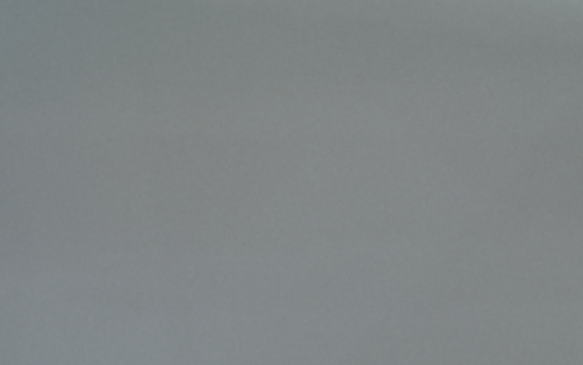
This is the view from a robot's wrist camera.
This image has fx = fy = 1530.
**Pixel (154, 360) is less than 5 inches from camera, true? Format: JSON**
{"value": true}

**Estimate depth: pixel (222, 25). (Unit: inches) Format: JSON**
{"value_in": 2.1}

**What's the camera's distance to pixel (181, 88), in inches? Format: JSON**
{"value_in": 2.2}

